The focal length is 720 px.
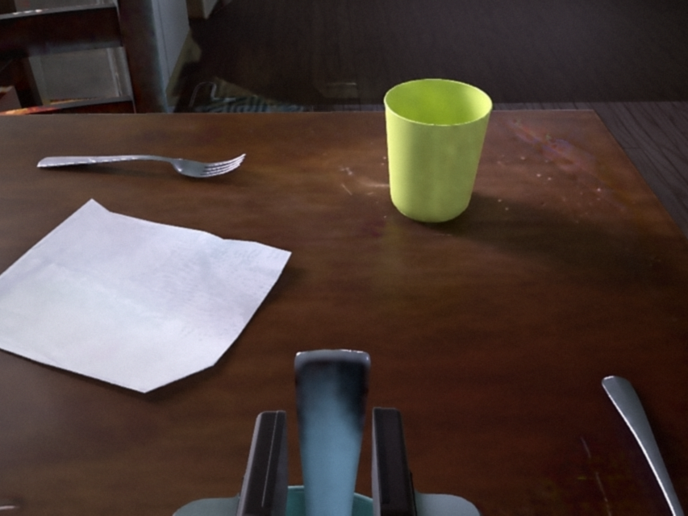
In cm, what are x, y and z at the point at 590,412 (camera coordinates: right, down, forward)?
(13.3, 8.4, 39.2)

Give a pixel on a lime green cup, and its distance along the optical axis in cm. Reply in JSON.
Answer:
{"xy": [435, 151], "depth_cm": 49.0}

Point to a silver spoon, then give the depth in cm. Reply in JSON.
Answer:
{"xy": [624, 405], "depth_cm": 38.8}

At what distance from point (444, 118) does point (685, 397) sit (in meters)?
0.264

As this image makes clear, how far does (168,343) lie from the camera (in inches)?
16.90

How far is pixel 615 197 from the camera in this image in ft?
1.867

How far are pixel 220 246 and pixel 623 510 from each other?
0.292 meters

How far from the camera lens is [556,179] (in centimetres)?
59.2

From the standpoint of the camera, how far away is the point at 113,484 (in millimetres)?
354

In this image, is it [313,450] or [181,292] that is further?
[181,292]

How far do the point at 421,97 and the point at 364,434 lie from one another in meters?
0.274

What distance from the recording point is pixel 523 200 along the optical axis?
0.566 meters

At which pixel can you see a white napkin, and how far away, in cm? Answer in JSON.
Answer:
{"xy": [123, 334], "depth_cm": 43.6}

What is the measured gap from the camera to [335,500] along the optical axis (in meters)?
0.181

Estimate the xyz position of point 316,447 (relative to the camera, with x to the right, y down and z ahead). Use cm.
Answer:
(-0.7, 4.6, 17.4)

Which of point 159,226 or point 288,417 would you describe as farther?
point 159,226

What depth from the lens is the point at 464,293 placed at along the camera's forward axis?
0.473 meters

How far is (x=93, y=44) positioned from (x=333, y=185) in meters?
0.418

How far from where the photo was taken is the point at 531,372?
416mm

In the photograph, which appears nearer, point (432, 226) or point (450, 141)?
point (450, 141)
